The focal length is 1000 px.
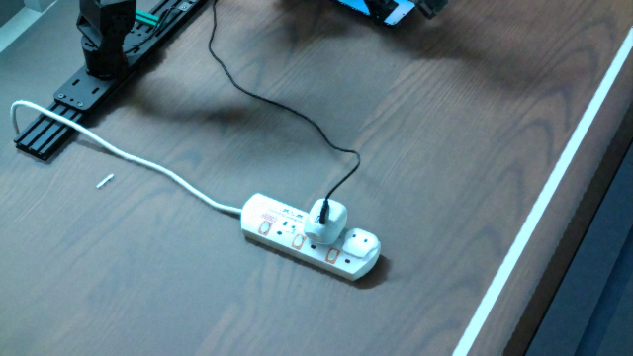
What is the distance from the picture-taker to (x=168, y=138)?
5.133ft

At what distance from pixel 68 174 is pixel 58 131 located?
85 millimetres

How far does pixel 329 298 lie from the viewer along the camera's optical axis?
53.53 inches

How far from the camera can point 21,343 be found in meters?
1.321

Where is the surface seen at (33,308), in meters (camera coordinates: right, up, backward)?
(-0.385, -0.177, -1.358)

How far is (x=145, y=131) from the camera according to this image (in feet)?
5.174

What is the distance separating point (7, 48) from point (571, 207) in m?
1.905

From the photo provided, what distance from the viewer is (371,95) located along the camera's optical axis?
5.319 feet

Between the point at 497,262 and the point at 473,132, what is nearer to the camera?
the point at 497,262

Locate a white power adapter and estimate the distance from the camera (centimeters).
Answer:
(324, 234), 136.5 centimeters

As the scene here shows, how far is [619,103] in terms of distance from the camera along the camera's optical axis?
62.95 inches

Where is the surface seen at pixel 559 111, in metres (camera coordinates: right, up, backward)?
(0.387, 0.106, -1.590)

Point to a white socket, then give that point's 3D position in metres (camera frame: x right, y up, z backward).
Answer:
(272, 226), at (-0.062, -0.069, -1.410)

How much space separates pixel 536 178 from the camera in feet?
4.909

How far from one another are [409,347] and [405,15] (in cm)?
64.7

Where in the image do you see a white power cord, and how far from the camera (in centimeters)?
[83,130], 154.6 centimeters

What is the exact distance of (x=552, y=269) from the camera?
138.5cm

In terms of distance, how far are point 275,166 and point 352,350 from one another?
0.344m

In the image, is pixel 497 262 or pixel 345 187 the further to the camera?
pixel 345 187

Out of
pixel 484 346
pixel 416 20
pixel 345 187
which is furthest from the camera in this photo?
pixel 416 20
